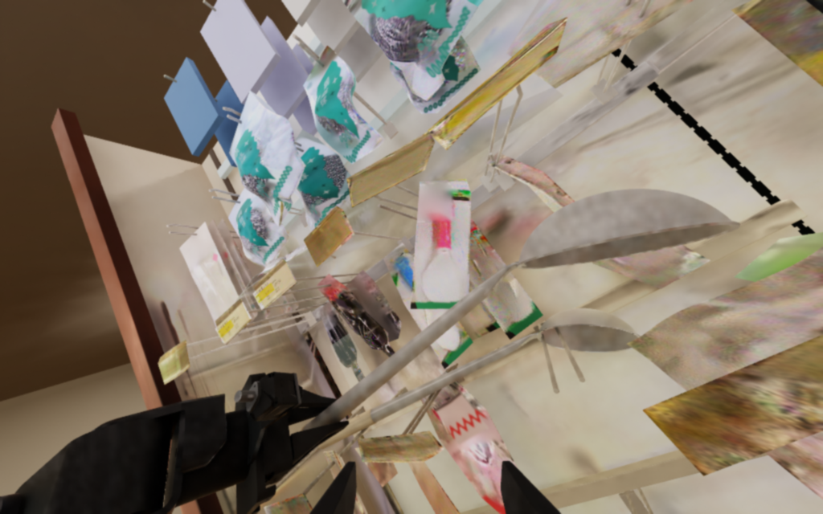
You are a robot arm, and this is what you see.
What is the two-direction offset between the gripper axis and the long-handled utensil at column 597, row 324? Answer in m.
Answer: 0.225 metres to the right and 0.032 metres down.
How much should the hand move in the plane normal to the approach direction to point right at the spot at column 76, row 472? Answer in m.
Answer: 0.221 metres to the left and 0.062 metres down.
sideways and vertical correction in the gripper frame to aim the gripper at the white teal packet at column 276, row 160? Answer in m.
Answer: 0.193 metres to the left and 0.177 metres up.
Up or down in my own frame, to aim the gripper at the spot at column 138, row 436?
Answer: Down.
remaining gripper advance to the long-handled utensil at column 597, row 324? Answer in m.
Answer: 0.220 metres.
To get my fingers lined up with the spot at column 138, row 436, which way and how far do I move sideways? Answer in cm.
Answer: 20.5 centimetres to the left.
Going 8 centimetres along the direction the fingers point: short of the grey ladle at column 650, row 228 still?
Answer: No.
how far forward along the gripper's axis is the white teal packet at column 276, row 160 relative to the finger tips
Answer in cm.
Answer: 28.7 centimetres.
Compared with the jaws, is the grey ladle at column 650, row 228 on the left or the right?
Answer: Right.
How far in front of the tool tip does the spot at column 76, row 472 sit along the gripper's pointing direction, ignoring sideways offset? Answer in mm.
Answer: 56 millimetres.
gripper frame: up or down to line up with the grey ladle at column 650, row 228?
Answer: Up.
